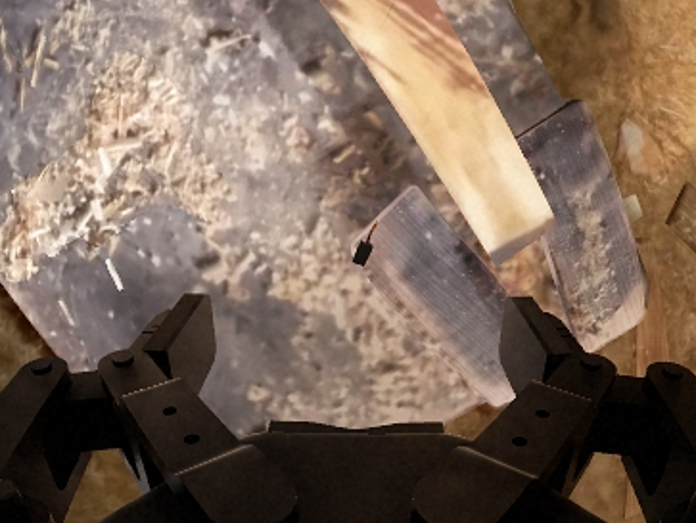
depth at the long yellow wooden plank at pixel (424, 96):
234 millimeters.
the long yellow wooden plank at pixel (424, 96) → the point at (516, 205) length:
71 millimeters.
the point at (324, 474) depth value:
76 millimeters.
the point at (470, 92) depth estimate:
233 millimeters.
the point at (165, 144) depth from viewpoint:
314 millimeters.
